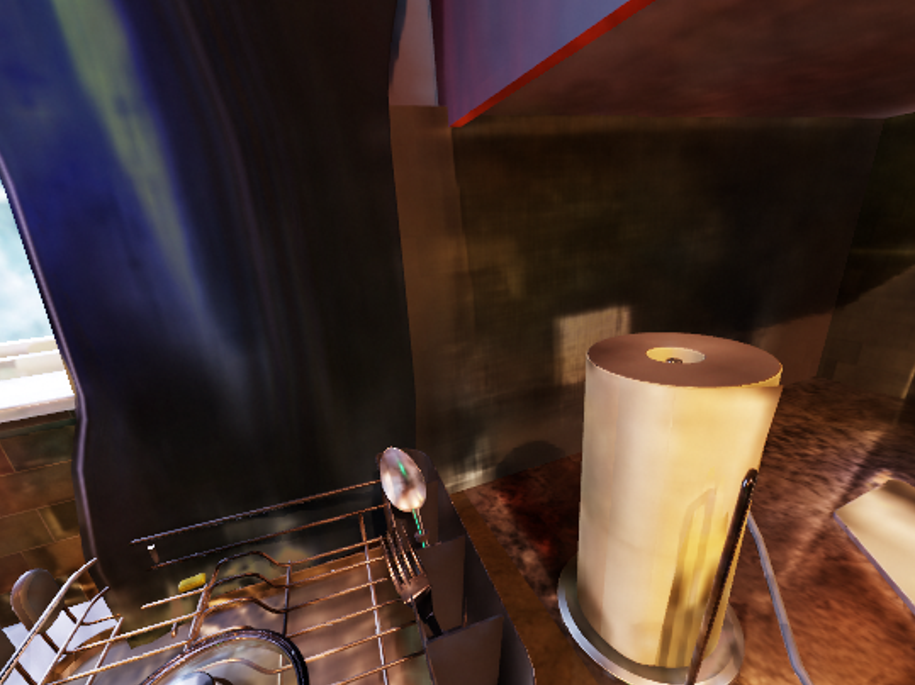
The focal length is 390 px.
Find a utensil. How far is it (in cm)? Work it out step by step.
Location: (406, 494)
Edges: (391, 448), (420, 534)
Apparent size = √((420 − 391)² + (534 − 448)²) = 91 px
True size ≈ 8.8 cm
Depth = focal length × true size ÷ apparent size = 390 × 8.8 ÷ 91 = 37.7 cm
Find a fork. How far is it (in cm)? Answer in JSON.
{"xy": [420, 584], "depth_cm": 28.3}
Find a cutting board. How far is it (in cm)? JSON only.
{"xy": [909, 543], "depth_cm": 45.8}
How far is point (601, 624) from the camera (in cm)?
37.7
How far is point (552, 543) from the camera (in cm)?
51.6
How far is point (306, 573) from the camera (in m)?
0.475
